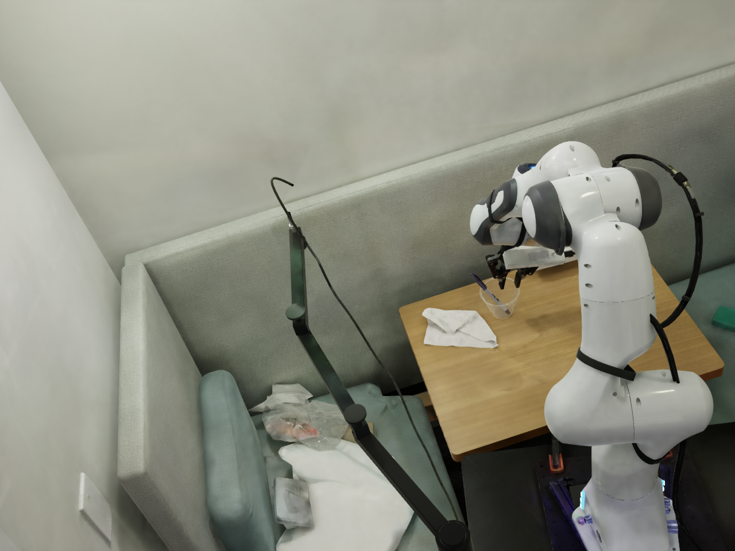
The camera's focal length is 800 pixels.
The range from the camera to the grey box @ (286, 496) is two hundred two centimetres.
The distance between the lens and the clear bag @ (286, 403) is two hundred twenty-six centimetres.
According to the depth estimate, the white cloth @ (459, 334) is two hundred centimetres from the camera.
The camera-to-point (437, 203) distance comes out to two hundred four centimetres.
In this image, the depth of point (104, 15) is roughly one hundred sixty-two centimetres.
